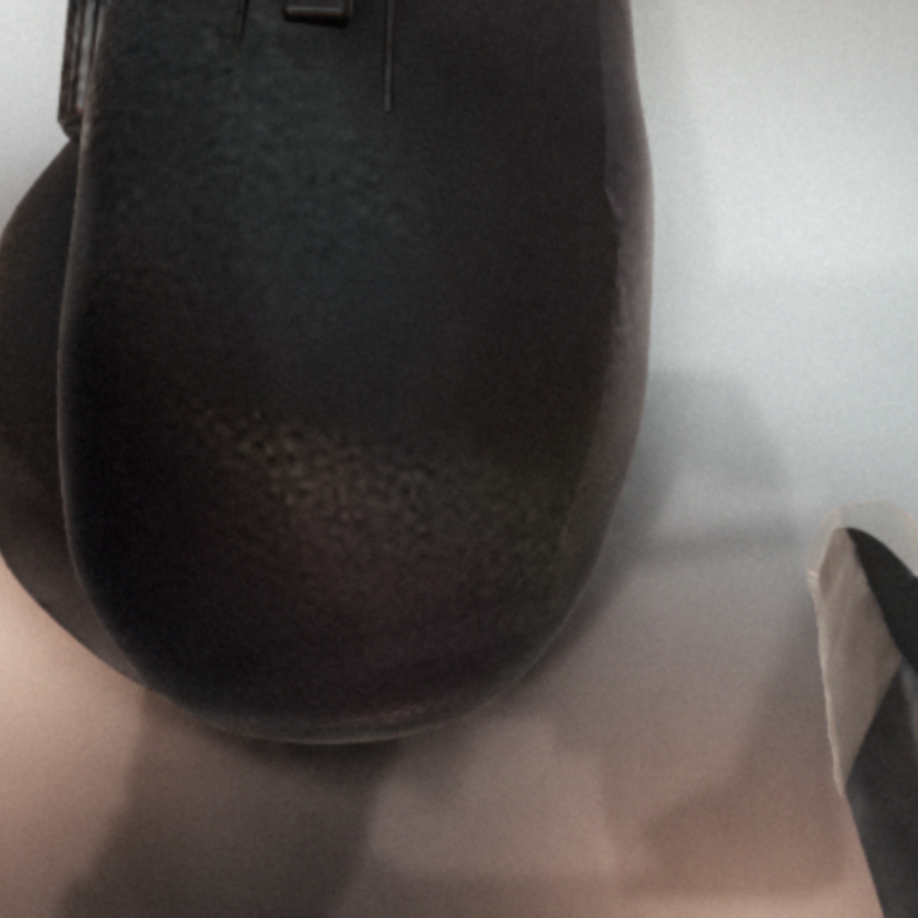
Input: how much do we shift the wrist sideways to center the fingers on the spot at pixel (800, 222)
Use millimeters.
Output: Around 55 mm right.
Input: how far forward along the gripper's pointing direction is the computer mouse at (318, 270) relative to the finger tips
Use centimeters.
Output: 0.6 cm from the fingertips.
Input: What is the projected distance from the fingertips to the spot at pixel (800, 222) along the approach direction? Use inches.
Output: 2.2 in or so.
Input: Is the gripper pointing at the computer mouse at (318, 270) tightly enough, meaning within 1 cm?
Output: no
